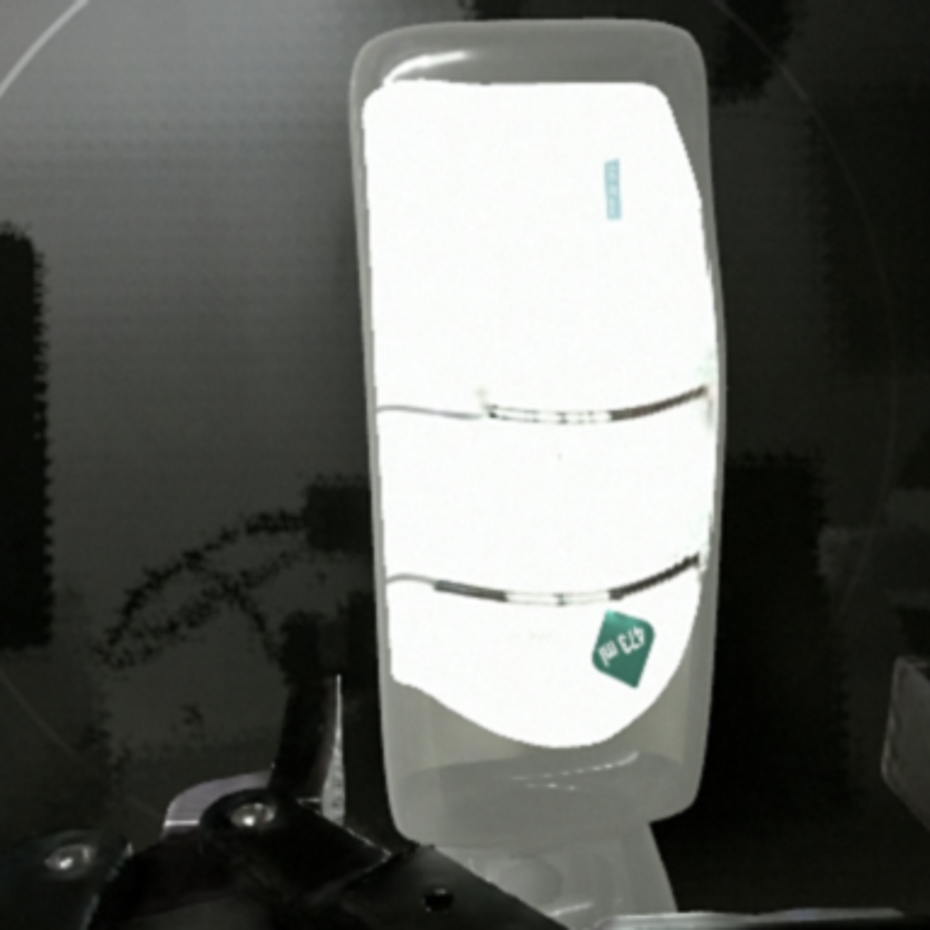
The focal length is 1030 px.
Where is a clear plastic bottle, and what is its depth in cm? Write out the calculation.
Pixel: (566, 224)
Edges: (372, 485), (723, 466)
Span in the image = √((723 − 372)² + (485 − 466)²) = 352 px
True span ≈ 6.7 cm
Distance from the camera = focal length × true span ÷ span in the image = 1030 × 6.7 ÷ 352 = 19.6 cm
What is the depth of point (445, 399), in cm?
18.9
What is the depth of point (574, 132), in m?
0.19
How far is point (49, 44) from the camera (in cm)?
23.6
